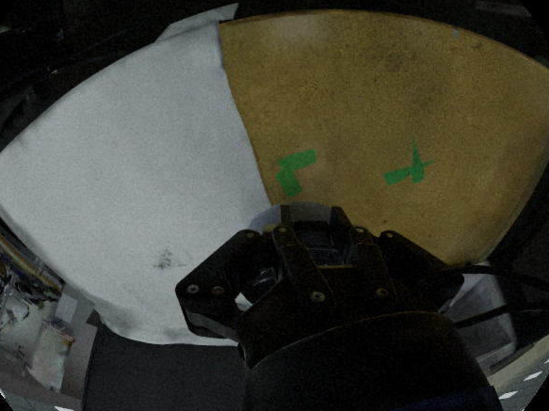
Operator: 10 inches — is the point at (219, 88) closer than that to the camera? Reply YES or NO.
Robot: YES
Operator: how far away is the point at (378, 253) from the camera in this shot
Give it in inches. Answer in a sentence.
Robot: The distance between the lens and the point at (378, 253) is 3.8 inches.
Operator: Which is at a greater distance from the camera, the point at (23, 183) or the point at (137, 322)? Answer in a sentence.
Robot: Between the point at (23, 183) and the point at (137, 322), the greater distance from the camera belongs to the point at (137, 322).
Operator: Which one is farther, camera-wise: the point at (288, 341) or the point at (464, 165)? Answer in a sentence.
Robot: Ranking the point at (288, 341) and the point at (464, 165) by depth, the farther comes out as the point at (464, 165).
